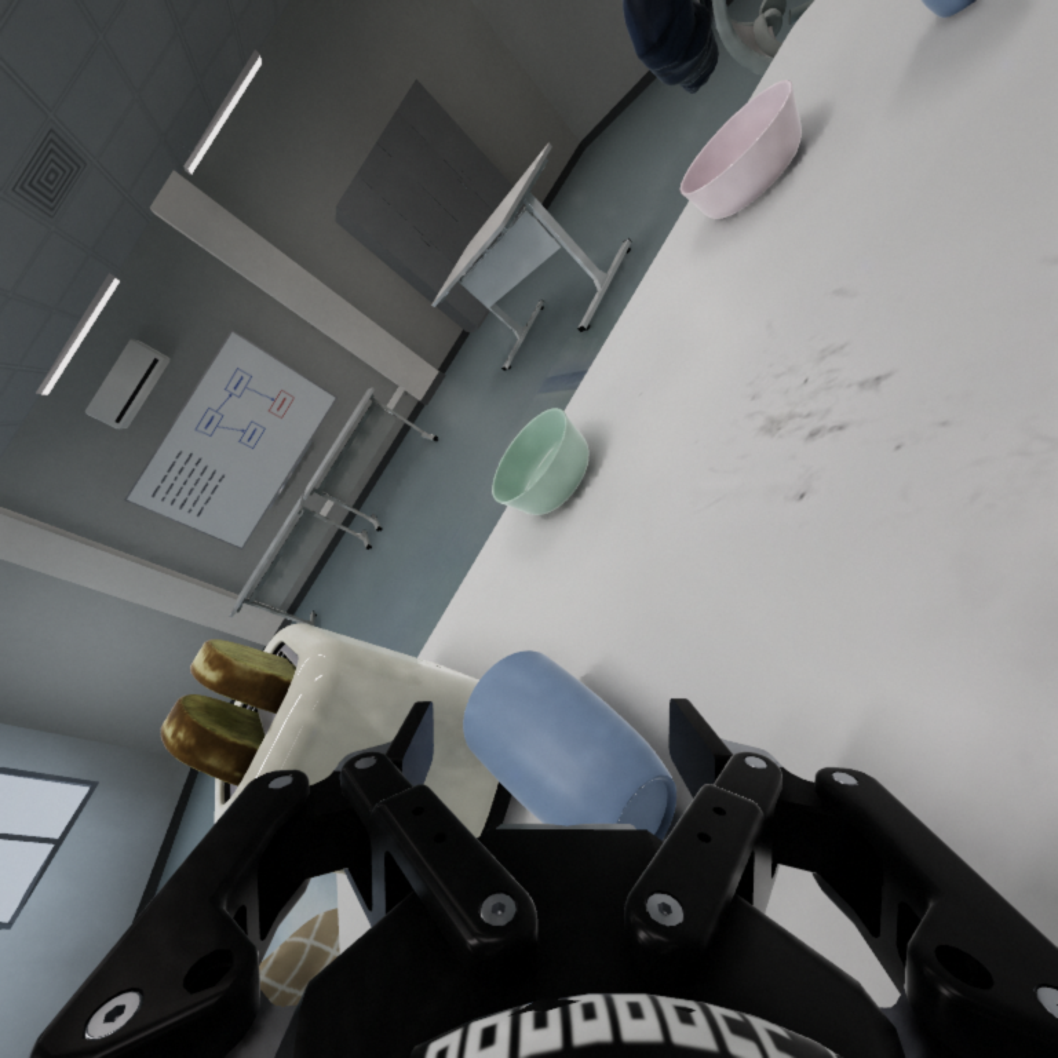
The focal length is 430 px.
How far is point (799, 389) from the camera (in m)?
0.286
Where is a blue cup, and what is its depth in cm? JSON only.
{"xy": [580, 752], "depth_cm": 20.6}
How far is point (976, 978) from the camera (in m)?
0.062
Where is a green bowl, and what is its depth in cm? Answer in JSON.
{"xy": [548, 458], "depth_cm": 50.3}
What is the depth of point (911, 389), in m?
0.230
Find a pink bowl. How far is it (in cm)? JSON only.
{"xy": [717, 167], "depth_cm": 49.3}
